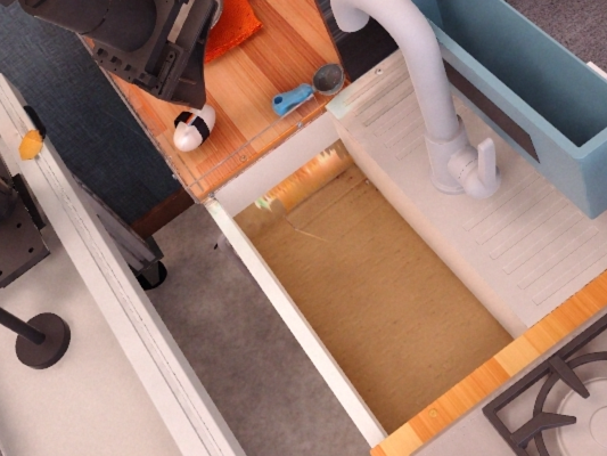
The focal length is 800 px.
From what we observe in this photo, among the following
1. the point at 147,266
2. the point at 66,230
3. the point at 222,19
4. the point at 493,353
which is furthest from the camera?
the point at 147,266

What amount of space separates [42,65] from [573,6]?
927 millimetres

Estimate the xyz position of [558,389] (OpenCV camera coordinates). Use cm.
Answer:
(19.5, 12.3, 60.8)

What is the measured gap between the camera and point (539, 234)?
68.4 centimetres

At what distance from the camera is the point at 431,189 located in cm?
73.9

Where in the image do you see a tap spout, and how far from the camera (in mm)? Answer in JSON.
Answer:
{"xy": [418, 59], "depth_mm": 585}

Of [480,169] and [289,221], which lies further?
[289,221]

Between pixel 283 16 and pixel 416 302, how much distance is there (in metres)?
0.360

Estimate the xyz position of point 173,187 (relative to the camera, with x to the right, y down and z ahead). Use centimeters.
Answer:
(-23.7, -7.4, 146.2)

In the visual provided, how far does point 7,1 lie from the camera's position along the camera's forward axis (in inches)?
23.66

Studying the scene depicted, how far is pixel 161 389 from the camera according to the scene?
0.735m

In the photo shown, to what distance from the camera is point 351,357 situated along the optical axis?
2.597 ft

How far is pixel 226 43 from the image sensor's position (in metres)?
0.899

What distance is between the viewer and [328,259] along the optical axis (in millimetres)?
861

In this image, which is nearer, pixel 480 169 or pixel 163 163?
pixel 480 169

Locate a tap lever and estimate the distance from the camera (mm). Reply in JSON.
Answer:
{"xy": [485, 173], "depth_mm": 639}

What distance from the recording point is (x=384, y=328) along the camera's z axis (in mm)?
795

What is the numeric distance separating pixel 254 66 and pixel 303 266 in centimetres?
22.7

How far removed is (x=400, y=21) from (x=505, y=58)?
128 mm
